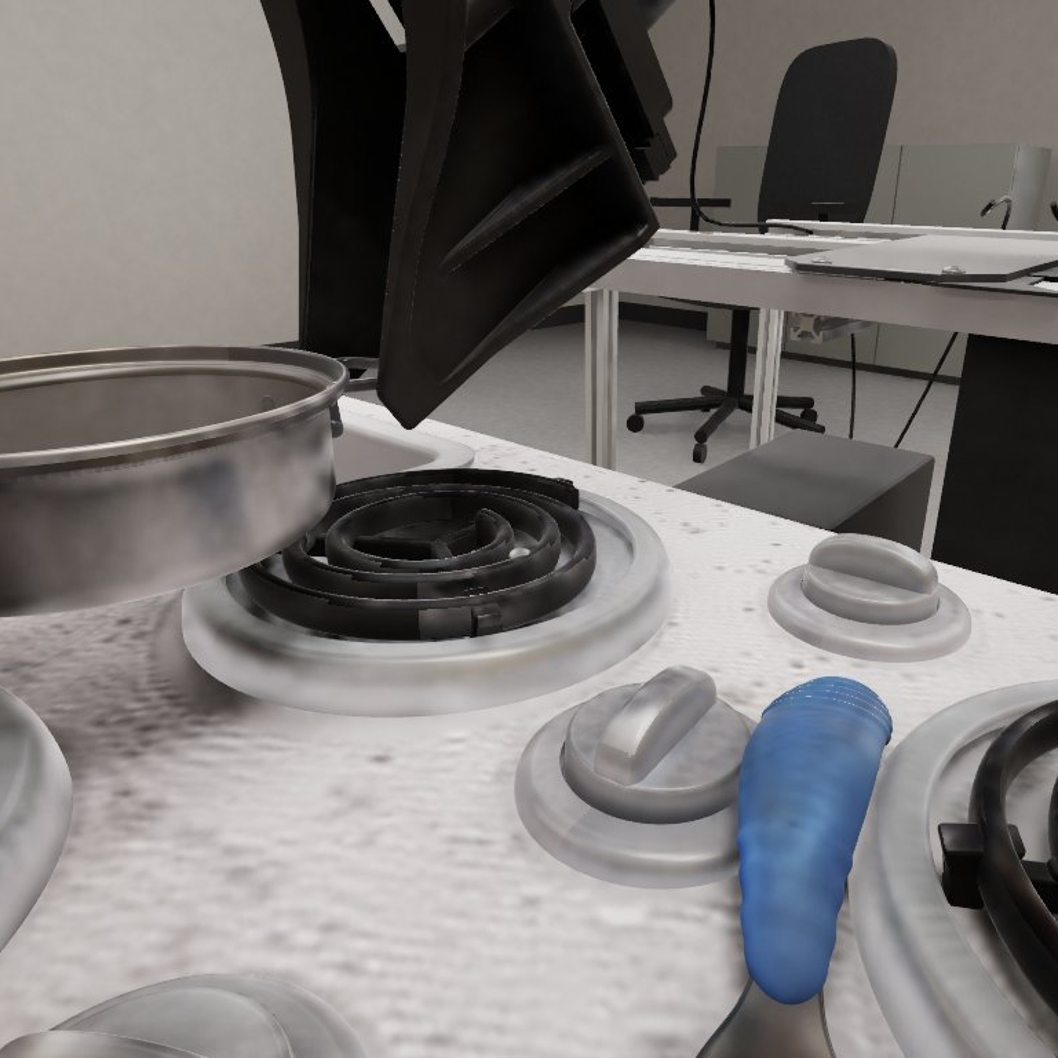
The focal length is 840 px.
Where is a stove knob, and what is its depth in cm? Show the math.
Location: (904, 579)
Endpoints: (806, 567), (937, 593)
Span in the image = √((937 - 806)² + (593 - 567)²) = 134 px
Physical span ≈ 3.5 cm
Distance from the camera = focal length · physical span / span in the image = 840 · 3.5 / 134 = 21.9 cm
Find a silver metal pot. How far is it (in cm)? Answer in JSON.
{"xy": [11, 477], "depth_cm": 12.5}
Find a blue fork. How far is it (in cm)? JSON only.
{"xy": [845, 723], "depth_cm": 15.1}
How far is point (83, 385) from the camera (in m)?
0.203
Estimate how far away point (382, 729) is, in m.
0.177
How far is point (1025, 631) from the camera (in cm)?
22.3
